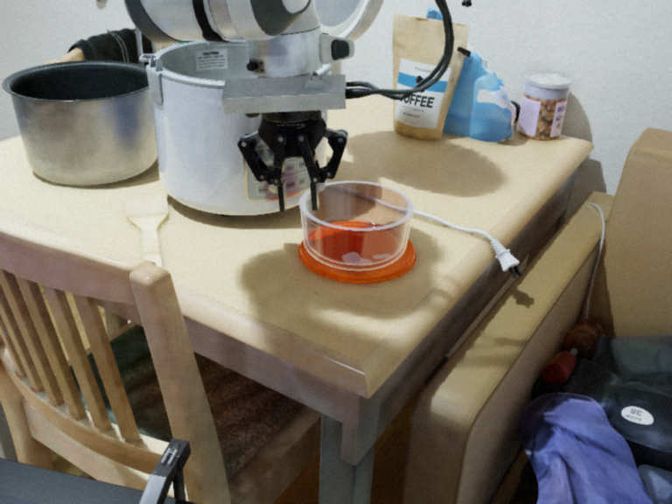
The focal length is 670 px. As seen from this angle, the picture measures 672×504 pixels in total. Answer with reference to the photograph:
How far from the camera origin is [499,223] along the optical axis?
3.308ft

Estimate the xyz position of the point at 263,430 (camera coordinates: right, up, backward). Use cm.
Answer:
(-11.2, -27.9, -105.0)

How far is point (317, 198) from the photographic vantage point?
2.850 ft

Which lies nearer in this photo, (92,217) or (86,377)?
(86,377)

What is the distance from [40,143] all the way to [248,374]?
1.702ft

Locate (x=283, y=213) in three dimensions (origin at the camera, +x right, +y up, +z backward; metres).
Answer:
(-0.080, 0.057, -1.013)

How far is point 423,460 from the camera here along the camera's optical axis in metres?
0.806

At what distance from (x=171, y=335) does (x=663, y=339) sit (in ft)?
2.596

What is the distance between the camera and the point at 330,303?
0.808 m

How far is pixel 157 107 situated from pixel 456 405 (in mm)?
567

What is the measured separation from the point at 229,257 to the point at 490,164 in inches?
21.78

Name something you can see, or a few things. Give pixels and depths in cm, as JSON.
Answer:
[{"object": "clear jar", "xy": [551, 108], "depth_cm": 129.5}, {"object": "wooden spatula", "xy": [145, 220], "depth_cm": 96.5}, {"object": "clear bowl", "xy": [369, 224], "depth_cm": 96.0}, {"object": "power cord", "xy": [510, 262], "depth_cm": 93.0}]

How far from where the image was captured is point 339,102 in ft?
2.351

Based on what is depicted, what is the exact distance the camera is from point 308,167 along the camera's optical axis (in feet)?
2.761

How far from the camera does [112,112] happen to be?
3.364ft

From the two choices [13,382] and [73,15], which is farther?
[73,15]

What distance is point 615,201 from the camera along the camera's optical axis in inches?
45.22

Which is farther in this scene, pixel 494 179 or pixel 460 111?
pixel 460 111
